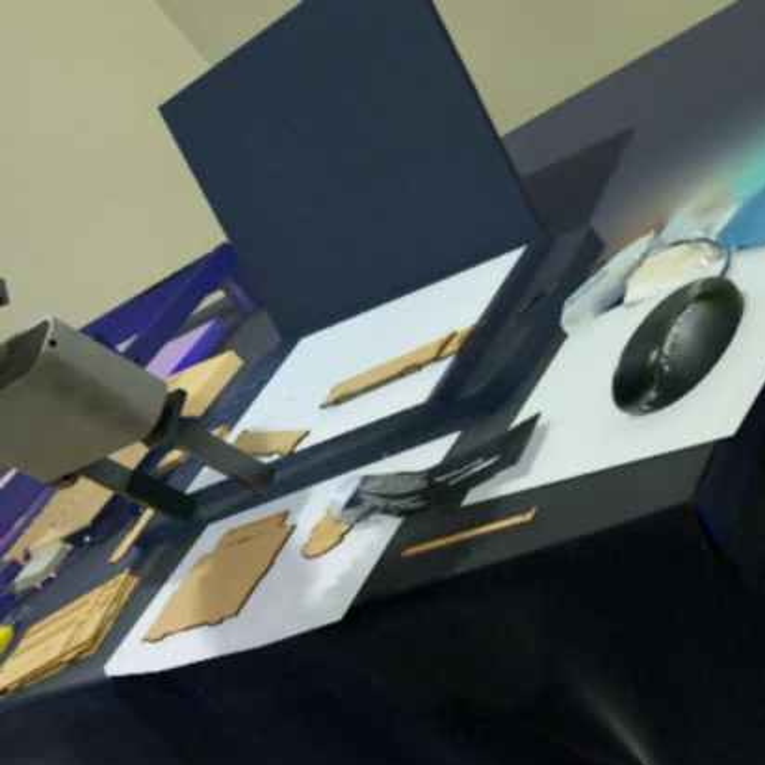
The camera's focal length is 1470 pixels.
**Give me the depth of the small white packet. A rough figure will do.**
Approximately 93 cm.

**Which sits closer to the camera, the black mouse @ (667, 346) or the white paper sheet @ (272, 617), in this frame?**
The black mouse is closer to the camera.

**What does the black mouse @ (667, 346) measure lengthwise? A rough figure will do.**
Somewhere around 9 cm.

